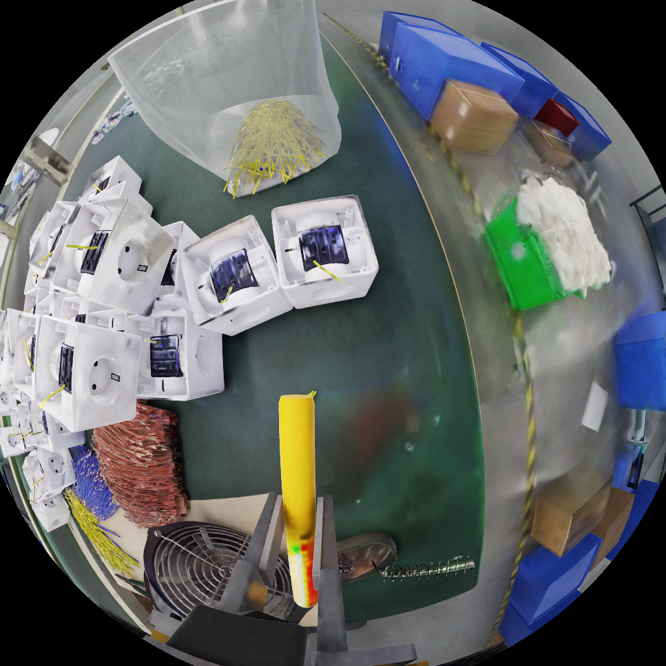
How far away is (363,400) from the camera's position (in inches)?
9.65

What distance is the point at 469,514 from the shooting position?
226mm

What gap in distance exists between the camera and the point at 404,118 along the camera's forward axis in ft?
3.82

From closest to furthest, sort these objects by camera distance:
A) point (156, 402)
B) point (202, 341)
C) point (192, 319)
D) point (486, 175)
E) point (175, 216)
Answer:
point (192, 319) → point (202, 341) → point (156, 402) → point (175, 216) → point (486, 175)

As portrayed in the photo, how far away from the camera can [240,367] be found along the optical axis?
9.78 inches

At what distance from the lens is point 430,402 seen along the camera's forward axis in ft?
0.80

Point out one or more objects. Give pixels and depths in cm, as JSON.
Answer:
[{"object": "green crate", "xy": [540, 267], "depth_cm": 78.4}, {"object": "housing", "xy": [128, 268], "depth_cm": 15.1}, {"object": "yellow stick", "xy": [304, 493], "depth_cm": 10.1}]

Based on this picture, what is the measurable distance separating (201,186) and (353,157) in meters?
0.22

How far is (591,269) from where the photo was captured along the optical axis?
0.65 m

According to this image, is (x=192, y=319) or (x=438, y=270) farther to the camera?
(x=438, y=270)

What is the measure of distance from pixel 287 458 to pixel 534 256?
1.20m

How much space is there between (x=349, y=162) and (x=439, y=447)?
0.37 metres

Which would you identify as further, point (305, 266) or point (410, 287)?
point (410, 287)

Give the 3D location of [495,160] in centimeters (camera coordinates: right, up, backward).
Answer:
(109.7, 116.7, -113.7)

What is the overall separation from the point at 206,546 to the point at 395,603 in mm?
292

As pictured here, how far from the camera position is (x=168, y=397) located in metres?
0.17

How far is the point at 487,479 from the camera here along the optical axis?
906mm

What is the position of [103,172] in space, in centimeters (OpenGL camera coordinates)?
(-37.6, 26.3, -21.7)
